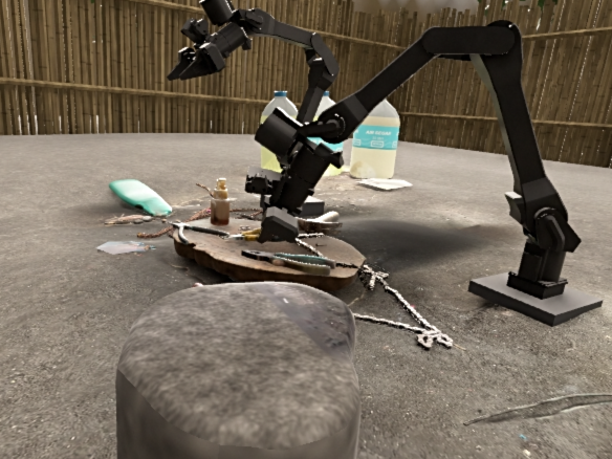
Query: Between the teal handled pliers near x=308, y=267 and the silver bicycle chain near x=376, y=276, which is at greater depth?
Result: The silver bicycle chain, it's more distant.
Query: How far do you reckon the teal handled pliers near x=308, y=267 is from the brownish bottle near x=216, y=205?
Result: About 0.308 m.
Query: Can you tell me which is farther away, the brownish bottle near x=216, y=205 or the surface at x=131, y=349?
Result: the brownish bottle near x=216, y=205
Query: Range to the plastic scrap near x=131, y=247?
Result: I'd estimate 0.872 m.
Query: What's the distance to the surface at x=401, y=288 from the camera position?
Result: Roughly 0.792 m from the viewpoint.
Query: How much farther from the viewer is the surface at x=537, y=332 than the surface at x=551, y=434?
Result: Approximately 0.178 m.
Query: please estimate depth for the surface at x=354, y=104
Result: It's about 0.691 m away.
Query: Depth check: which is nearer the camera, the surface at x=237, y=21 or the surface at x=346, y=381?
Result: That would be the surface at x=346, y=381.
